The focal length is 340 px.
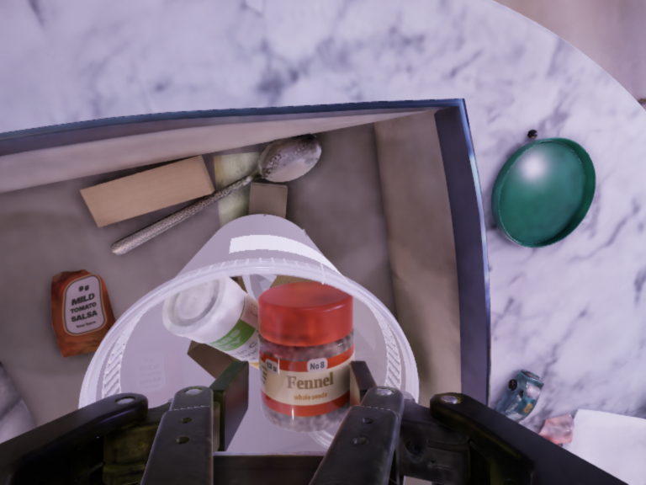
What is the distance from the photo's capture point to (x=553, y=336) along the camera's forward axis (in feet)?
1.10

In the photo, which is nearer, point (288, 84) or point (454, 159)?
point (454, 159)

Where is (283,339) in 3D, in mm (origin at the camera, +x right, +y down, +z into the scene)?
(-16, 39, 135)

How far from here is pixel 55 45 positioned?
0.665ft

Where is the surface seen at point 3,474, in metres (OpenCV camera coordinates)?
(-0.062, 0.045, 0.066)

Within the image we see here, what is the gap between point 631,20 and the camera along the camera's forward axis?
1028 mm

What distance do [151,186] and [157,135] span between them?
0.08 metres

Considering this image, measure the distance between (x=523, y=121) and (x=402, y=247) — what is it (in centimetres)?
14.3

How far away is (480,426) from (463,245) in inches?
4.21

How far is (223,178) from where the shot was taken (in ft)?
0.78

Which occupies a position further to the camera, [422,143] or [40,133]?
[422,143]

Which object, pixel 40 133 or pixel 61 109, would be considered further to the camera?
pixel 61 109

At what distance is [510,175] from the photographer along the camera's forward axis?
0.27 meters

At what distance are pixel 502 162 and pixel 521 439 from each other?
0.806 feet

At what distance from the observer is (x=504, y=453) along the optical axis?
0.08 meters

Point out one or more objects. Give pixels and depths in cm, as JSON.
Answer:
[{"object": "small toy car", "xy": [531, 389], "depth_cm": 32.7}, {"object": "red capped spice jar", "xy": [294, 381], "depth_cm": 13.6}, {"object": "sachet", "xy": [86, 333], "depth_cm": 24.3}, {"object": "green lid", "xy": [531, 197], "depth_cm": 28.2}, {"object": "teaspoon", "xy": [280, 162], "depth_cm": 23.9}, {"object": "wooden block", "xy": [187, 173], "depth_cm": 21.8}]

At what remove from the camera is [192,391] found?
0.346 feet

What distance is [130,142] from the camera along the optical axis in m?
0.15
